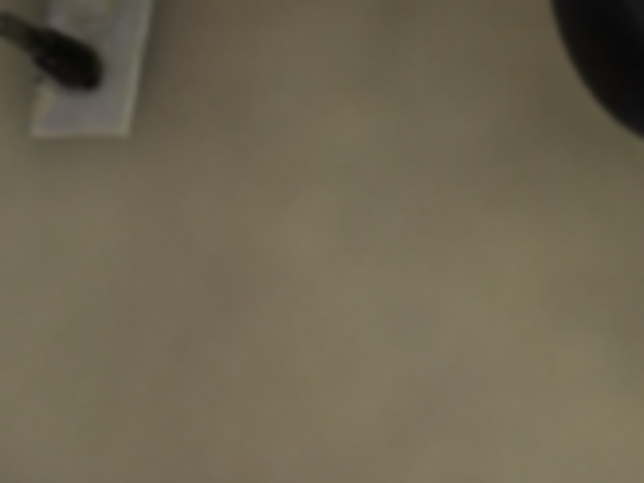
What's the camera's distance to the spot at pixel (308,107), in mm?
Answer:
Approximately 652 millimeters.
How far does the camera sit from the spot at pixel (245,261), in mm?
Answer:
Approximately 642 millimeters.
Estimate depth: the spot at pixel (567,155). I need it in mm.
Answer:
Approximately 569 millimeters.
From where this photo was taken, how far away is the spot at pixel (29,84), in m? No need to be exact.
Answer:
Approximately 0.76 meters.
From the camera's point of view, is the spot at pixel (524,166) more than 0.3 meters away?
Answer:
Yes.
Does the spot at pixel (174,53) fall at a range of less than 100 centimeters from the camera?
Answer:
Yes.
